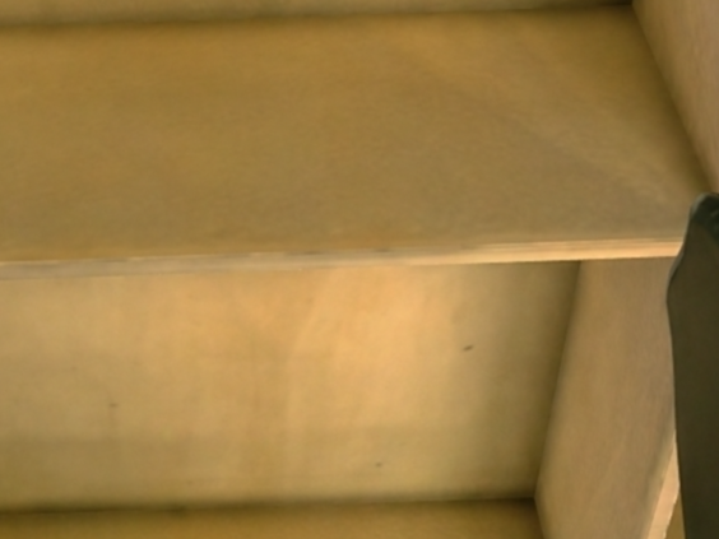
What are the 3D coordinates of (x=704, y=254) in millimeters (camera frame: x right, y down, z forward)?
(27, -1, 119)

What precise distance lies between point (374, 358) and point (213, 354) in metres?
0.027

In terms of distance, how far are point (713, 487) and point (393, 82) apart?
0.085 m

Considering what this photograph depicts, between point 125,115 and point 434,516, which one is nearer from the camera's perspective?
point 125,115

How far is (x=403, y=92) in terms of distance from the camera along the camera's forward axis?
18.9cm

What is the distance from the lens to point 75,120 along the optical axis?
18.3 cm

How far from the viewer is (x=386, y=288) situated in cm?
23.9

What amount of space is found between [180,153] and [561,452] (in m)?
0.107

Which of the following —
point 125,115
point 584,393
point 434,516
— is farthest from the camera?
point 434,516

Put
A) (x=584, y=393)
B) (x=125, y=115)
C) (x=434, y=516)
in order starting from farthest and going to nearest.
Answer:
(x=434, y=516)
(x=584, y=393)
(x=125, y=115)

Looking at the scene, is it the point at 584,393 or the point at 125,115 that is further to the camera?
the point at 584,393

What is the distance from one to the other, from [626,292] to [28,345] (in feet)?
0.314

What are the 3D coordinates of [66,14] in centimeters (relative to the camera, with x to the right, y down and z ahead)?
(-3.9, -3.4, 19.7)

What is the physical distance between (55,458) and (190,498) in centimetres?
2.7

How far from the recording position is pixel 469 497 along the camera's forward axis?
0.280m

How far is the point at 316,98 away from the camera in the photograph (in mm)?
188

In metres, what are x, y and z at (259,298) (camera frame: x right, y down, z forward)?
(-0.016, 0.005, 0.238)

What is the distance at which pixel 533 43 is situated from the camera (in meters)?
0.198

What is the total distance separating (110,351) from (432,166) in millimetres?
86

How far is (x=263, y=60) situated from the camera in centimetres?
19.3

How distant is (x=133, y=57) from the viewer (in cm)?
19.3

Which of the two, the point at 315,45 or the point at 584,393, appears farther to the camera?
the point at 584,393

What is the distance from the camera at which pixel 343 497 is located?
27.7cm
